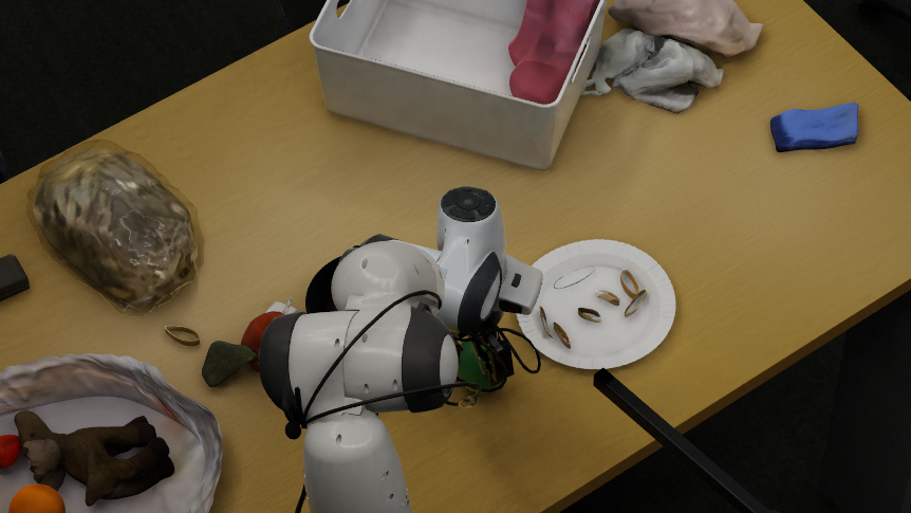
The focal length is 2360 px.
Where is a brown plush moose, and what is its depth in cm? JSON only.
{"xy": [36, 440], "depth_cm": 314.9}
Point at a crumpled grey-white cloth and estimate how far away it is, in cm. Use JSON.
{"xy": [650, 70], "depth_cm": 354.4}
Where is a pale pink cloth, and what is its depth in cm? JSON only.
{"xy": [662, 11], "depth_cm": 355.7}
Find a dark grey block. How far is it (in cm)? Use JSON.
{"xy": [4, 284], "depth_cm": 331.6}
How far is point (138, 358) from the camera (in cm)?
328.4
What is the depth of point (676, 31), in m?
3.549
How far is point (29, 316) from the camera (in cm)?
332.0
